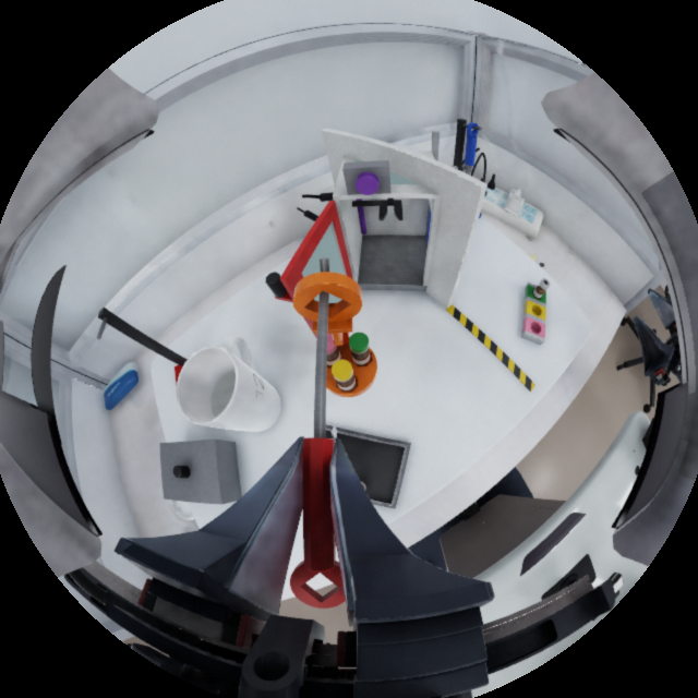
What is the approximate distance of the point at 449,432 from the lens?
28.9 cm

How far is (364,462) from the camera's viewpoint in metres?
0.284

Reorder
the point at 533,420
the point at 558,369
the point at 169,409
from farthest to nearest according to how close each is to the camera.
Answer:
1. the point at 169,409
2. the point at 533,420
3. the point at 558,369

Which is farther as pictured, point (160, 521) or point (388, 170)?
point (160, 521)

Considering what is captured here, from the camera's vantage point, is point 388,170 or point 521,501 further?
point 521,501

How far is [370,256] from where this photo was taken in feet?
1.283

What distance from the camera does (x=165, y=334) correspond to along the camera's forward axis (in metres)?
0.504

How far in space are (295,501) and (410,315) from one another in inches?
12.39

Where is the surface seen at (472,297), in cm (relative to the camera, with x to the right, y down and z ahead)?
(19.0, -7.9, 35.5)

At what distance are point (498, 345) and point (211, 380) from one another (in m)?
0.388

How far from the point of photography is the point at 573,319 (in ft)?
1.023

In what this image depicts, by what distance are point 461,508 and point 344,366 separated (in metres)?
0.290

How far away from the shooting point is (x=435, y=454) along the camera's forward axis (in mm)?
281

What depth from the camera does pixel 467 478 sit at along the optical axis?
31.0 cm

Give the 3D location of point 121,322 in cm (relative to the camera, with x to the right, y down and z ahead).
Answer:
(-29.1, -3.4, 23.4)

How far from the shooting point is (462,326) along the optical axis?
0.339 meters

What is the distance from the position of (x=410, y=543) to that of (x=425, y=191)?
17.45 inches
